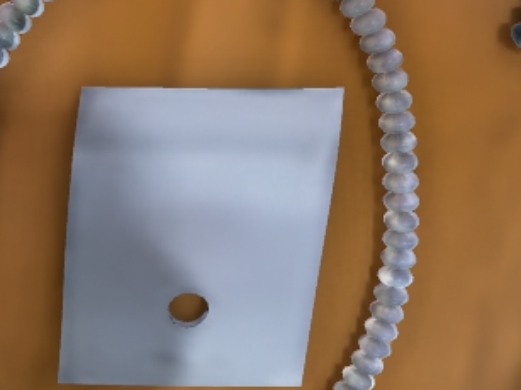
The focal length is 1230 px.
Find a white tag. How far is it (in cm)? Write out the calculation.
Pixel: (228, 219)
Edge pixels: (192, 386), (209, 88)
Apparent span = sqrt((209 - 192)^2 + (386 - 88)^2) = 298 px
True span: about 3.6 cm
Distance = focal length * true span / apparent span = 1230 * 3.6 / 298 = 14.9 cm
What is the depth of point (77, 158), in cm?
13.7
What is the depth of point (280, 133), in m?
0.136
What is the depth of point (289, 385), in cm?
14.9
